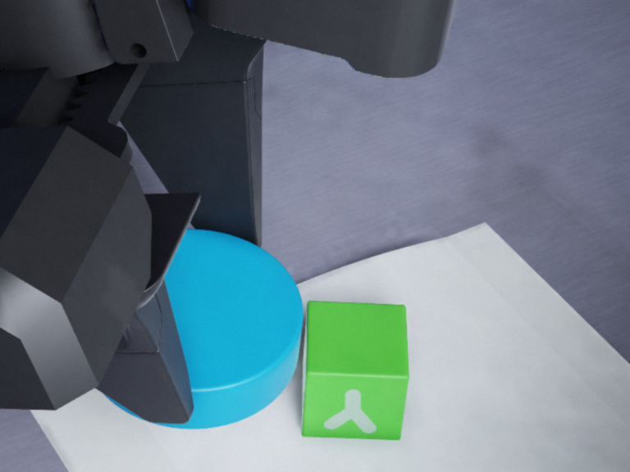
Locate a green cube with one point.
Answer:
[341, 370]

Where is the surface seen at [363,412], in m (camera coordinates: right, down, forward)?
(0.013, 0.047, 0.406)

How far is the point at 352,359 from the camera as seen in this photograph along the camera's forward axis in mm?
400

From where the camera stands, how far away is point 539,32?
22.04 inches

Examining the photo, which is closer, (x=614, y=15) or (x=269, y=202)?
(x=269, y=202)

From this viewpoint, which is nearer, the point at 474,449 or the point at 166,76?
the point at 166,76

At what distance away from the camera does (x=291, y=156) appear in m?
0.50

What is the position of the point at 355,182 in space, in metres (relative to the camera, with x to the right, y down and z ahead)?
(0.013, -0.017, 0.493)

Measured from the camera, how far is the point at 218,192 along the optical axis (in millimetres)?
368

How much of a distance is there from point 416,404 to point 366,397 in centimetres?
2.6

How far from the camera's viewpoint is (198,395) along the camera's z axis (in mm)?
341

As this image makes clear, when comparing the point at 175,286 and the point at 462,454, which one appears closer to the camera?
the point at 175,286

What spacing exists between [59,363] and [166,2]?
0.07m

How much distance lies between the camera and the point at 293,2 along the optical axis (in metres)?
0.27

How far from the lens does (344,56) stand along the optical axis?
270mm

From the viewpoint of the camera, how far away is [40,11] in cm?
27.6

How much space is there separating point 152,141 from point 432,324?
118 mm

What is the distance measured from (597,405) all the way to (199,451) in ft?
0.37
